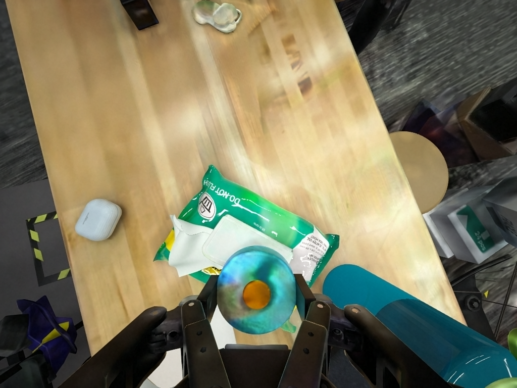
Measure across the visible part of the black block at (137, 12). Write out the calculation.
Real size ≈ 4.3 cm
Endpoints: (129, 16), (151, 6)
Size in pixels = √((151 − 129)² + (16 − 6)²) = 24 px
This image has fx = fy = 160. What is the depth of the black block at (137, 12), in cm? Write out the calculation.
Depth = focal length × real size / size in pixels = 160 × 4.3 / 24 = 28.7 cm
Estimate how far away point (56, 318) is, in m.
0.397
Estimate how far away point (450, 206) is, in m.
1.099
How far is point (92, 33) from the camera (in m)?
0.306
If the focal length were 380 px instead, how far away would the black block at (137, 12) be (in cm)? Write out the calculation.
Depth = focal length × real size / size in pixels = 380 × 4.3 / 24 = 68.1 cm
